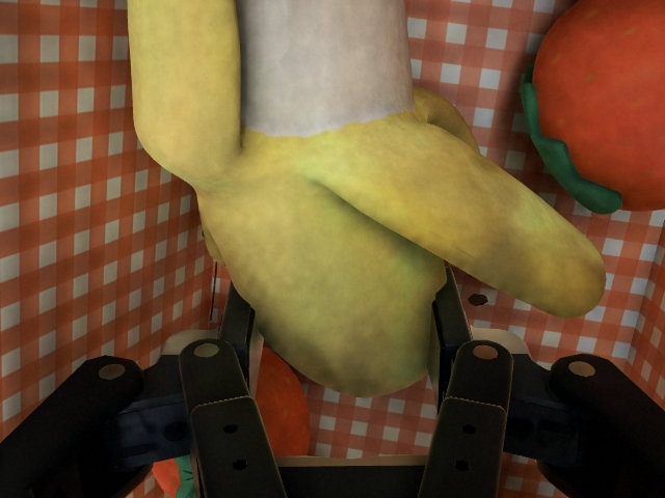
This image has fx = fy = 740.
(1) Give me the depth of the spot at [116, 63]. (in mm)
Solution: 162mm or so.
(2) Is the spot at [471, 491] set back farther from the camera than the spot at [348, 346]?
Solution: No
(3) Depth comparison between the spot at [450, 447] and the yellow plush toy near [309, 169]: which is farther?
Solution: The yellow plush toy near [309, 169].
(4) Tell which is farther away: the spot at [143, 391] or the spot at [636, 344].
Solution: the spot at [636, 344]
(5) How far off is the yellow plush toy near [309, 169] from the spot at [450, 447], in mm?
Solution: 60mm
